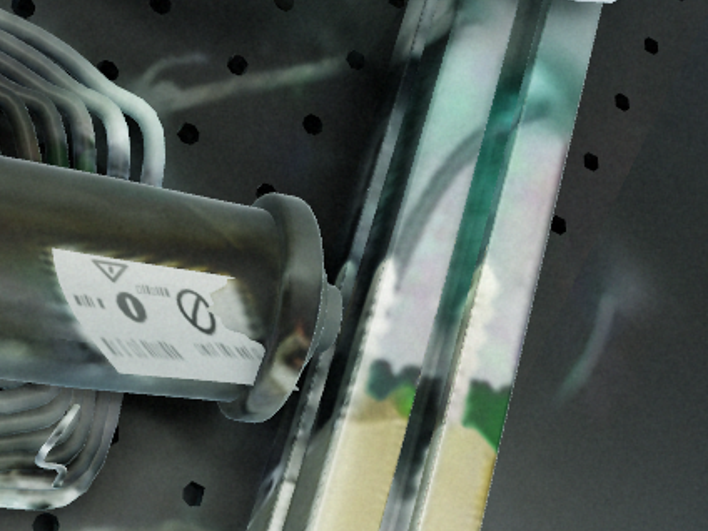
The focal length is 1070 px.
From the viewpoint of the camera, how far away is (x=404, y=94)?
28.7 cm

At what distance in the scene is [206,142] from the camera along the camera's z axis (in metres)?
0.274

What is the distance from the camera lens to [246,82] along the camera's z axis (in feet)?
0.930

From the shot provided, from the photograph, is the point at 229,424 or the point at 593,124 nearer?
the point at 229,424

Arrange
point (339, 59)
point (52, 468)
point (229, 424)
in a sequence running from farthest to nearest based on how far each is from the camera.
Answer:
point (339, 59) → point (229, 424) → point (52, 468)

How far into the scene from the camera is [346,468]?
225 millimetres

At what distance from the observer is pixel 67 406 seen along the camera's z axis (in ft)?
0.744

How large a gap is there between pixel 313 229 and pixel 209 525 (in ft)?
0.258

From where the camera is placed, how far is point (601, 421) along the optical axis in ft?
1.052

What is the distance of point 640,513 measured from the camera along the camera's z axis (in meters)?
0.318

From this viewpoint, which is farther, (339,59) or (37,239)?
(339,59)

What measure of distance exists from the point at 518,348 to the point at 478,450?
0.027 metres

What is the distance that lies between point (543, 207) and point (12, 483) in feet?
0.462

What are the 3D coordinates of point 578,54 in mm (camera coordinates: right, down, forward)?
(57, -54, 285)

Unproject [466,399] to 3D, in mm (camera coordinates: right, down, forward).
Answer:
(25, 30, 242)

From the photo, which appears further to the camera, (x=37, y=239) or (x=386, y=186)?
(x=386, y=186)

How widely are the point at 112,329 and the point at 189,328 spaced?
1.5 centimetres

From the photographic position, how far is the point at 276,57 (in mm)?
290

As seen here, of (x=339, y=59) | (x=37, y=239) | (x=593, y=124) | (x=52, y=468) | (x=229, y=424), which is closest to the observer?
(x=37, y=239)

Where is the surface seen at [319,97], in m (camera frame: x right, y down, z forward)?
(-0.009, -0.045, 0.292)

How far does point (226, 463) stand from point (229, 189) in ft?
0.229

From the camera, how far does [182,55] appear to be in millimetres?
277

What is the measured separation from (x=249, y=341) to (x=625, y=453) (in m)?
0.154
